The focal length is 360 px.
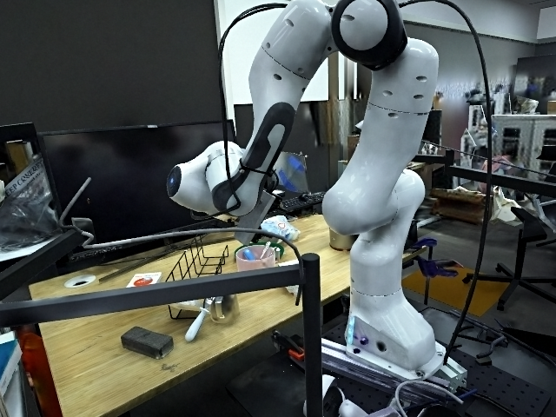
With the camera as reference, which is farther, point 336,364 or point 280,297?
point 280,297

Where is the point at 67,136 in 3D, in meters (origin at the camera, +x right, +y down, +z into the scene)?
(-0.706, -0.240, 1.221)

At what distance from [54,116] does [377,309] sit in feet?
7.61

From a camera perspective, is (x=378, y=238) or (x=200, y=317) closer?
(x=378, y=238)

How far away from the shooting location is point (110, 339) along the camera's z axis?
912 mm

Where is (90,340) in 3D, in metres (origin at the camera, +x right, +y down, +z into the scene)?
(-0.468, 0.332, 0.910)

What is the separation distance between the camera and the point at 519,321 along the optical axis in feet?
6.82

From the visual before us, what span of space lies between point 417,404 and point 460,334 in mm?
281

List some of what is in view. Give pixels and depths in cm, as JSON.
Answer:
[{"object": "black whiteboard eraser", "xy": [135, 343], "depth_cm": 85.0}]

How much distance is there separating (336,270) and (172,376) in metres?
0.62

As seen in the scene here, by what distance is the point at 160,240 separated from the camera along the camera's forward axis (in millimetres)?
1979

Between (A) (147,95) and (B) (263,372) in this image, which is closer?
(B) (263,372)

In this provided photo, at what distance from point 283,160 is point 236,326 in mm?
1187

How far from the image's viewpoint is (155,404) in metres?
1.66

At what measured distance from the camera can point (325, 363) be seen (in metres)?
0.80

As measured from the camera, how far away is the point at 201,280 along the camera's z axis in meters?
0.49

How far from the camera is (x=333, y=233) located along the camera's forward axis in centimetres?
134.6

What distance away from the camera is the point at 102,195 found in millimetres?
1278
